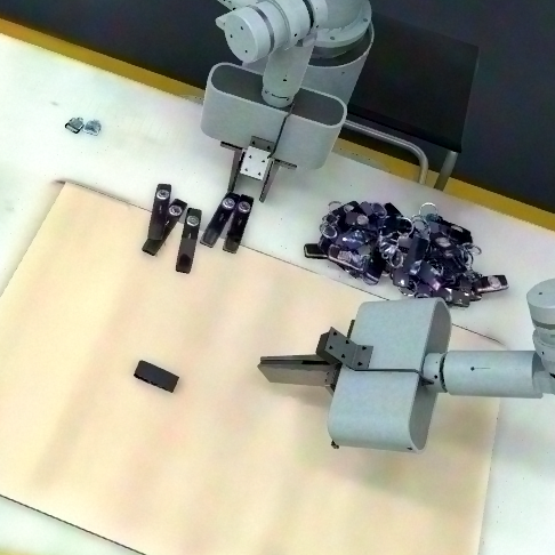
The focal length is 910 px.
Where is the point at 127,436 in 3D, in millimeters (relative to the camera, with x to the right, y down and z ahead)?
(-159, 167, 960)

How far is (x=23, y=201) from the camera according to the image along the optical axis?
1.08m

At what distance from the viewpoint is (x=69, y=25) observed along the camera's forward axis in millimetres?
2241

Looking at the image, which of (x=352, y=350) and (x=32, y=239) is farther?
(x=32, y=239)

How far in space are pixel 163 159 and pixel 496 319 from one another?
1.504 ft

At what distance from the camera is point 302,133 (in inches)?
39.72

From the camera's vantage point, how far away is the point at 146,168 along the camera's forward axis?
1.14 meters

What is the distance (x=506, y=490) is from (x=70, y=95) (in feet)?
2.36

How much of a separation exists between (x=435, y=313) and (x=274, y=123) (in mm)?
279

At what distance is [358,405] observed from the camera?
86.6cm

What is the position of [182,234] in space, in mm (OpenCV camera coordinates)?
(-116, -52, 1094)

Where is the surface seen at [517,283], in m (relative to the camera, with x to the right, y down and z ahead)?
(0.300, 0.006, 1.171)

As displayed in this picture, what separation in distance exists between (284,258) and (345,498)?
29.5 cm

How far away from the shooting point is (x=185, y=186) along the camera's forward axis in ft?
3.74

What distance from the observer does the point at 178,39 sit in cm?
229.2

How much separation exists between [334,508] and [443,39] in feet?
3.76

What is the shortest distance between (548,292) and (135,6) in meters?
1.80

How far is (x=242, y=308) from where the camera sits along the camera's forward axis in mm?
1064

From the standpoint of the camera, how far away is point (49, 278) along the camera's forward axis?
1.03 meters

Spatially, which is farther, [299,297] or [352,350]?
[299,297]
